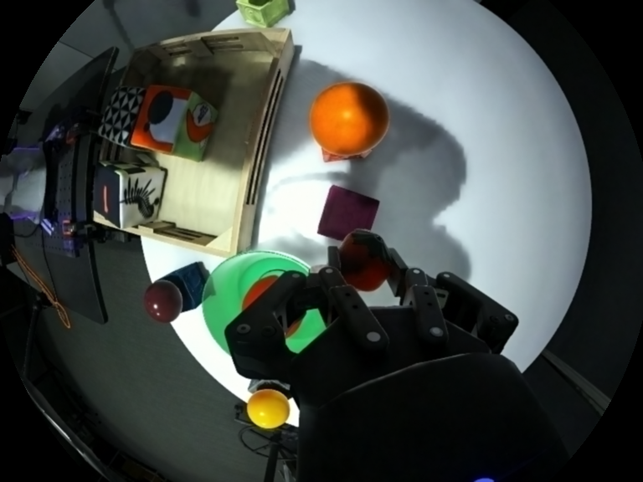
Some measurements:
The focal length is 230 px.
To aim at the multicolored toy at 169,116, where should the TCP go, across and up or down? 20 centimeters left, then 14 centimeters up.
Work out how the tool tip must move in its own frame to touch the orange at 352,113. 1 centimeter left, then 11 centimeters up, then 2 centimeters forward.
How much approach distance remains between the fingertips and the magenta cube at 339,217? 7 centimeters.
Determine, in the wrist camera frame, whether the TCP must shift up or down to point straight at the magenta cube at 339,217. Up.
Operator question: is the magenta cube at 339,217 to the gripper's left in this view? Yes.
